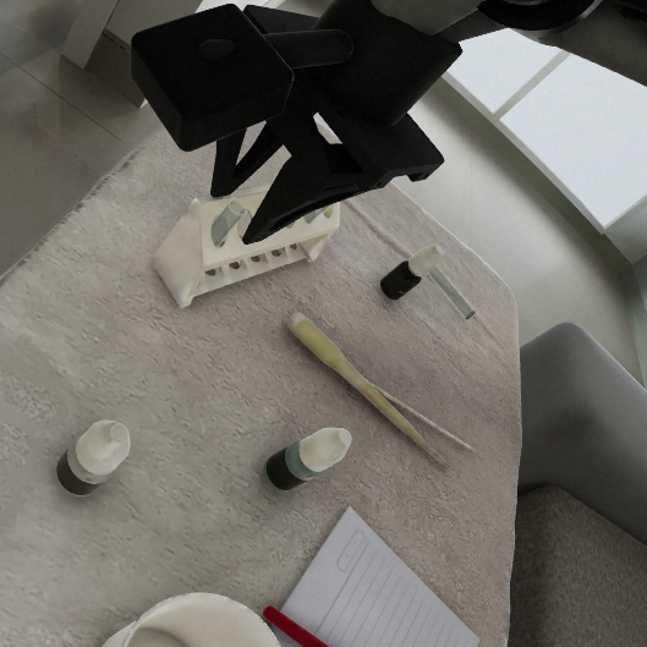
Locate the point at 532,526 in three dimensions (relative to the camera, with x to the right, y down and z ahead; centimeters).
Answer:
(44.1, 43.0, 113.9)

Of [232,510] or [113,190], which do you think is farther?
[113,190]

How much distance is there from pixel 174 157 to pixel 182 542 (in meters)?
0.268

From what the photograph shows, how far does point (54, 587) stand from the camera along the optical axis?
0.217 m

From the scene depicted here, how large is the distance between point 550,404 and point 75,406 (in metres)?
1.104

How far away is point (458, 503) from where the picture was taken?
403 mm

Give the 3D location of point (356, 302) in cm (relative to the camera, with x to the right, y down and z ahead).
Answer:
(2.5, -1.6, 44.8)

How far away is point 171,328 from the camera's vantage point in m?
0.329

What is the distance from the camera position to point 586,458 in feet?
3.733

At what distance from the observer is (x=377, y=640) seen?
0.299 metres

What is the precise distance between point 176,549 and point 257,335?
149 millimetres

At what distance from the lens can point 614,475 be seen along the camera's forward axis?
45.86 inches

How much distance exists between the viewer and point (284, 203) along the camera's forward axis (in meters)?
0.256

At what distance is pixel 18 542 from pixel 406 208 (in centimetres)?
47.1

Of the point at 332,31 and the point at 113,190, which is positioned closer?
the point at 332,31

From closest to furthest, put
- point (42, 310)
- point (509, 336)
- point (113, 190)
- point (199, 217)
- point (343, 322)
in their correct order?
point (42, 310), point (199, 217), point (113, 190), point (343, 322), point (509, 336)

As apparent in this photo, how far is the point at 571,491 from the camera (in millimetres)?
1230
